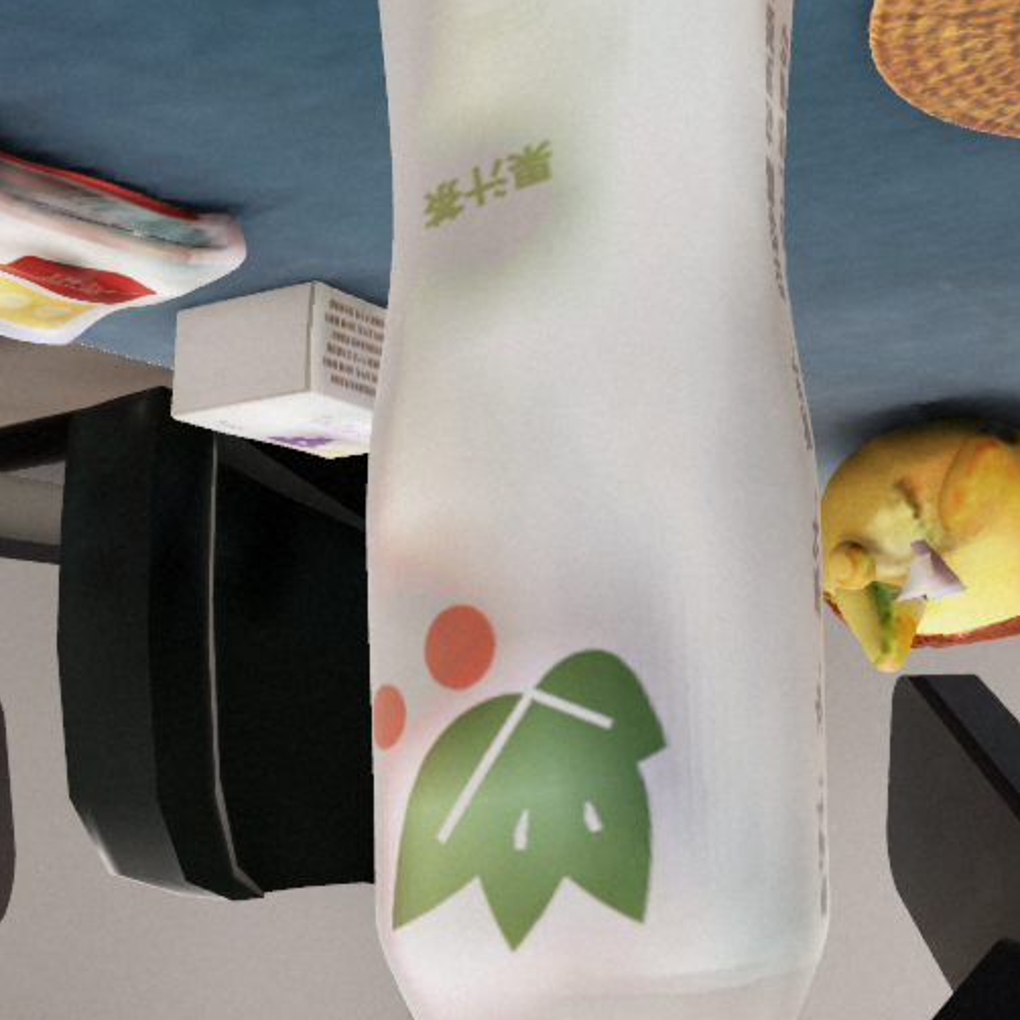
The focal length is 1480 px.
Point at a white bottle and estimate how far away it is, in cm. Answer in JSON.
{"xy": [555, 574], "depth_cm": 17.2}
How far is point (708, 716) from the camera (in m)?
0.17
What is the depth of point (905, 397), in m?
0.64
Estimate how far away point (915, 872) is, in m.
0.14
